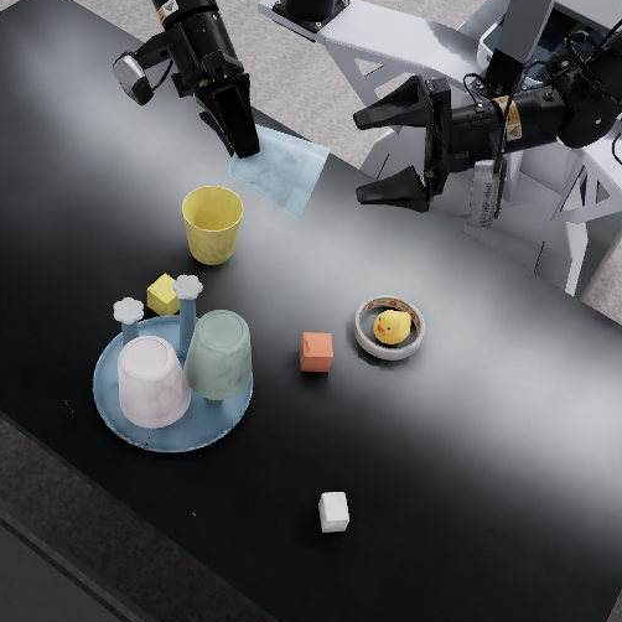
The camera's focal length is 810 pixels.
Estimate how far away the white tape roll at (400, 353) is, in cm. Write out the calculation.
Real size ≈ 8.8 cm
Edges: (355, 316), (422, 338)
Size in the image = √((422 - 355)² + (338 - 316)²) = 71 px
Distance from the camera = focal length · real size / size in the image = 810 · 8.8 / 71 = 100.4 cm
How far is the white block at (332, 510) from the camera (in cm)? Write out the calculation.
Real size ≈ 4.4 cm
Edges: (330, 491), (336, 531)
Size in the image = √((336 - 330)² + (531 - 491)²) = 40 px
Distance from the camera = focal length · real size / size in the image = 810 · 4.4 / 40 = 89.1 cm
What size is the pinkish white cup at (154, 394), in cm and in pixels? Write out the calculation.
Real size ≈ 10.1 cm
Edges: (152, 335), (156, 427)
Size in the image = √((156 - 152)² + (427 - 335)²) = 92 px
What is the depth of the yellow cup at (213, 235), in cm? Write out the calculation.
Real size ≈ 10.0 cm
Edges: (213, 185), (213, 264)
Size in the image = 264 - 185 = 79 px
Distance from the camera = focal length · real size / size in the image = 810 · 10.0 / 79 = 102.5 cm
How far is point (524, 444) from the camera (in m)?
0.97
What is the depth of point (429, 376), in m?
1.01
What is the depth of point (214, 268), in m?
1.05
